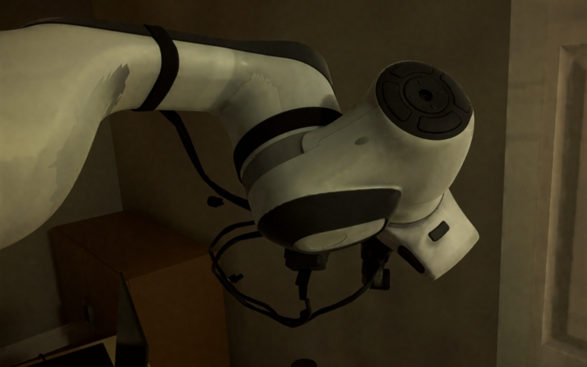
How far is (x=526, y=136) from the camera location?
36.43 inches

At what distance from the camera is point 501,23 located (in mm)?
1047

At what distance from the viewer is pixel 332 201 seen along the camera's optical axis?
0.330m

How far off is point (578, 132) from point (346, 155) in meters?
0.720

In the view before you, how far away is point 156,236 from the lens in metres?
2.444

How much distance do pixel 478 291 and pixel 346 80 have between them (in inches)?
27.51

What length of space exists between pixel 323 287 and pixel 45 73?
154.4 centimetres

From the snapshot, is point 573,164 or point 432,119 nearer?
point 432,119

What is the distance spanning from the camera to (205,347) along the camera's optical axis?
220.9cm

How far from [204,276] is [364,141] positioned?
1.944m

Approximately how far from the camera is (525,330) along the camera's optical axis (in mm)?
1003

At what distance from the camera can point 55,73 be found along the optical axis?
0.238 m

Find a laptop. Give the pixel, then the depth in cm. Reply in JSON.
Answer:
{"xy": [133, 354], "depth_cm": 83.7}

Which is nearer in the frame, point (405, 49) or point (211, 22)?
point (405, 49)

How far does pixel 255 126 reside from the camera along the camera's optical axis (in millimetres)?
358

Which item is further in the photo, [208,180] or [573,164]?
[573,164]

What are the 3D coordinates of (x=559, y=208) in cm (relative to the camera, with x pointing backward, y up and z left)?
(-91.0, -4.9, -51.3)

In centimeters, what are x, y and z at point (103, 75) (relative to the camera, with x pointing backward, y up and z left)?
(-27.2, 6.2, 10.9)
